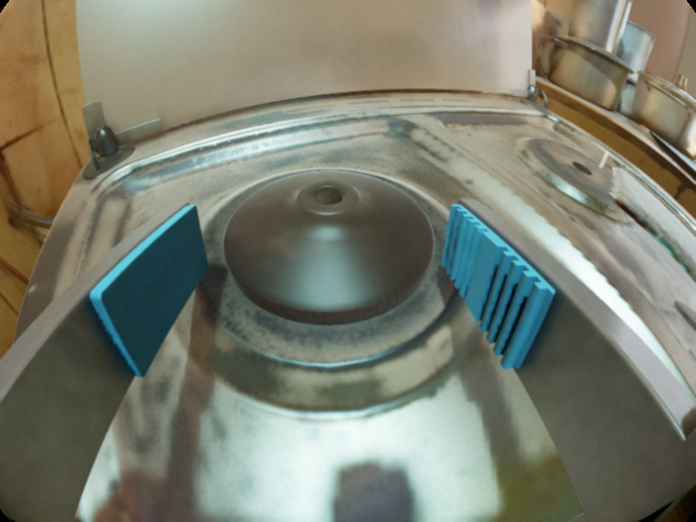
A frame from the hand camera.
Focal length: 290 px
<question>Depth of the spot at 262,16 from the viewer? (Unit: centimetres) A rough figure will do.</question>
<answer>16 cm</answer>
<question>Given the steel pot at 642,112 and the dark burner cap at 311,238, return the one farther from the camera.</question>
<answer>the steel pot</answer>
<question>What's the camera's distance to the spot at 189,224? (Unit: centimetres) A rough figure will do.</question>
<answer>7 cm</answer>
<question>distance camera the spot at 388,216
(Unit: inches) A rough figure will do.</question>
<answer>4 in</answer>
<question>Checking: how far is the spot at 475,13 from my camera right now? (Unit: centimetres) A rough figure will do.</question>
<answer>22 cm</answer>
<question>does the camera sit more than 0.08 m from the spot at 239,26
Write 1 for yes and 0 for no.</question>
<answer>1</answer>
